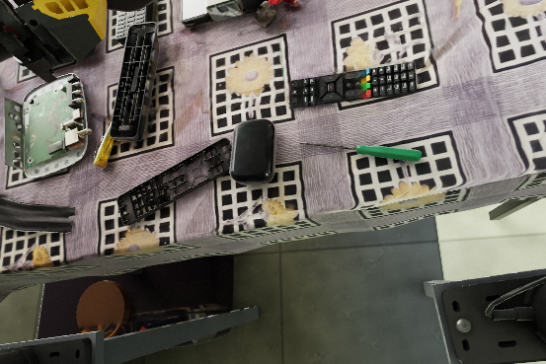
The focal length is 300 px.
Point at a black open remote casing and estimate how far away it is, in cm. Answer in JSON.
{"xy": [130, 108], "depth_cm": 45.1}
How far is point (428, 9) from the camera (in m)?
0.379
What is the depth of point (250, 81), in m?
0.423
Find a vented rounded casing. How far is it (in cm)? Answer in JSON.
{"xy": [10, 122], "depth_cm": 47.2}
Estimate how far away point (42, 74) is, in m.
0.293
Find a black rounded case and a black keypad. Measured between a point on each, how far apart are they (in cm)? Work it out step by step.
Black rounded case: at (261, 165), depth ≈ 36.3 cm
Black keypad: at (365, 80), depth ≈ 37.8 cm
Gap in the image plane ≈ 17.2 cm
Depth gap = 37.8 - 36.3 = 1.5 cm
Straight-line distance = √(gap in the image plane² + depth gap²) = √(17.2² + 1.5²) = 17.3 cm
